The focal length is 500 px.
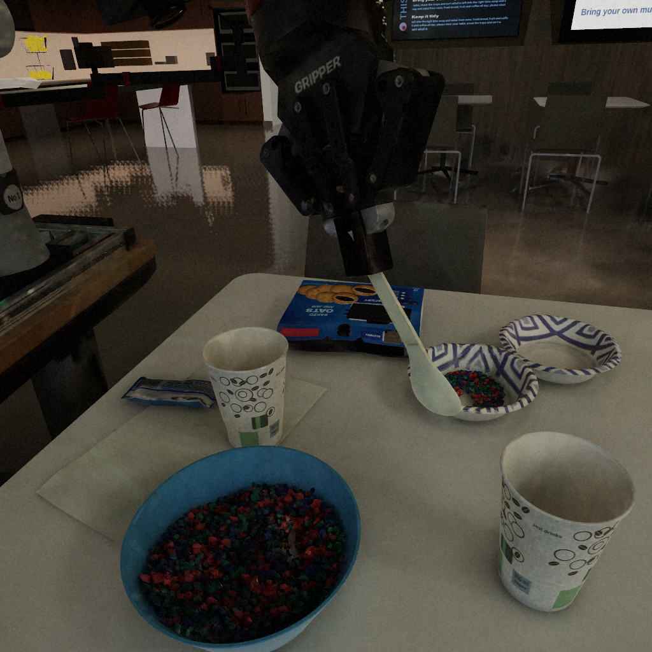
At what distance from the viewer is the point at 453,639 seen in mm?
366

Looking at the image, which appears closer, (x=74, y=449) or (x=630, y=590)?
(x=630, y=590)

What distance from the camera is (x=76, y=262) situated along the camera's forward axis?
86.0 centimetres

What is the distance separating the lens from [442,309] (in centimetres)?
82.4

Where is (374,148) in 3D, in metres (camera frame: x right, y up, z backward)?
(0.027, 0.100, -0.282)

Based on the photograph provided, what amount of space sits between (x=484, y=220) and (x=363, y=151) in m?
0.865

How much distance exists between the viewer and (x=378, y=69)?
0.254 metres

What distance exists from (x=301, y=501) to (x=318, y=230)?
83.3cm

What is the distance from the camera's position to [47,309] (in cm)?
78.6

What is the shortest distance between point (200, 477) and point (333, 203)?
278 mm

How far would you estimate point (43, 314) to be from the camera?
2.534 ft

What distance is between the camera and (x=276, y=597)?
1.169 feet

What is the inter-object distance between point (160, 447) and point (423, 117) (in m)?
0.445

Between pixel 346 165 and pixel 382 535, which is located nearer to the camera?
pixel 346 165

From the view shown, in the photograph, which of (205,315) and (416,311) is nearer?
(416,311)

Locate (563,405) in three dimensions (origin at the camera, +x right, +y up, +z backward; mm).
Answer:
(283, -94, -597)

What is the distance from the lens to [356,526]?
1.235 ft
